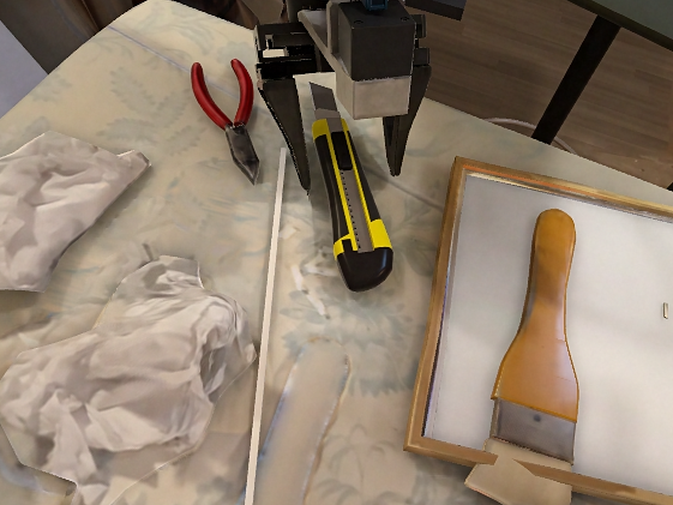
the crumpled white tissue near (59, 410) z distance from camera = 266mm
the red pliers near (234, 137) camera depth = 377mm
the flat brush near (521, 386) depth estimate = 284mm
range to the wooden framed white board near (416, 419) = 272mm
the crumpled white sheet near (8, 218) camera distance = 305mm
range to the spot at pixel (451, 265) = 326mm
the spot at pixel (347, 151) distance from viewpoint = 362mm
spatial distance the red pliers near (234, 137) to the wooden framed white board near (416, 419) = 235mm
